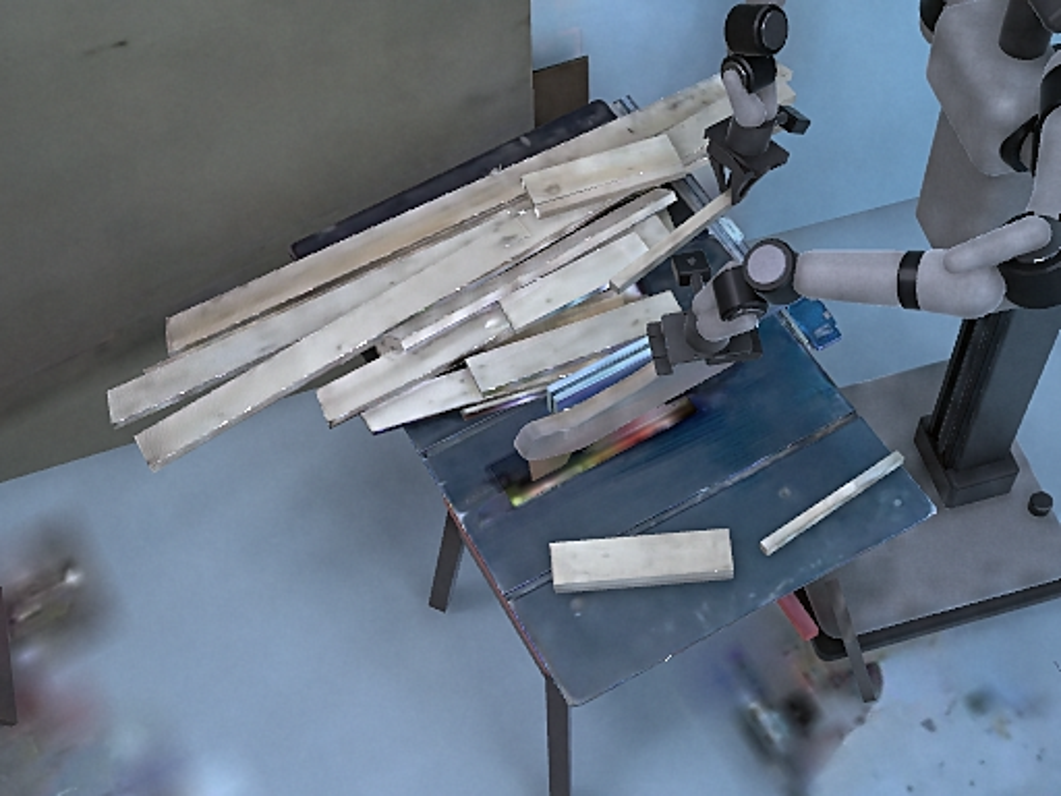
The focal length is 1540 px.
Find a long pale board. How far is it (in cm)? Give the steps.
Location: (220, 401)
Edges: (143, 454), (565, 211)
Size in the image = √((565 − 143)² + (454 − 211)²) = 487 px
Real size ≈ 72.7 cm
Distance from the camera = focal length × real size ÷ size in the image = 1540 × 72.7 ÷ 487 = 229.9 cm
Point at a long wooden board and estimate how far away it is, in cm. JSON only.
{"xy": [284, 280], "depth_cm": 236.2}
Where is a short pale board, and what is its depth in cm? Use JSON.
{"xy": [585, 282], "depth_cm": 228.1}
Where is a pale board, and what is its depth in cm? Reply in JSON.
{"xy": [444, 394], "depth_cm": 223.0}
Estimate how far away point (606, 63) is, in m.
2.771
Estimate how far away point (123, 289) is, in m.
2.745
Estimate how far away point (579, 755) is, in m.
2.768
